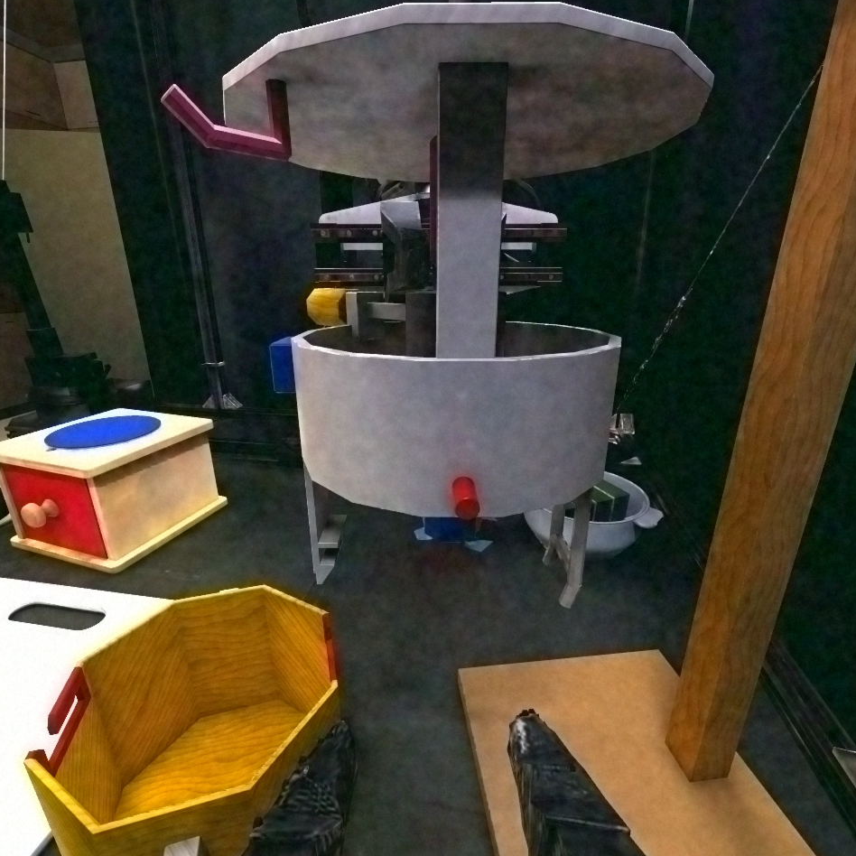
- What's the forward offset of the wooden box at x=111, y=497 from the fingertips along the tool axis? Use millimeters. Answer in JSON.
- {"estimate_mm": 290}
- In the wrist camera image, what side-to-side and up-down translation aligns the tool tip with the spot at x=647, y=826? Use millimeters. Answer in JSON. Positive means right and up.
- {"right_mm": 106, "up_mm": -154}
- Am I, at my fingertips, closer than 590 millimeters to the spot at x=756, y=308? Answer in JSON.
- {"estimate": true}
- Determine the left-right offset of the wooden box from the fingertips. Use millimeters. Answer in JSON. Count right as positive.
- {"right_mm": -294}
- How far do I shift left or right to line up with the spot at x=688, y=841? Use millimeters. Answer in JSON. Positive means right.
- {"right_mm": 122}
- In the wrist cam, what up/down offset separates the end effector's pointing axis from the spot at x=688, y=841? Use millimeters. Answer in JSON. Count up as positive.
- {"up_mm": -153}
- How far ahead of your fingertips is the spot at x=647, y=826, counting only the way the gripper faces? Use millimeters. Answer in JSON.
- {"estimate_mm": 54}
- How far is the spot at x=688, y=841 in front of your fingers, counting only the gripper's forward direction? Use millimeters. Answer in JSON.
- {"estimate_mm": 48}
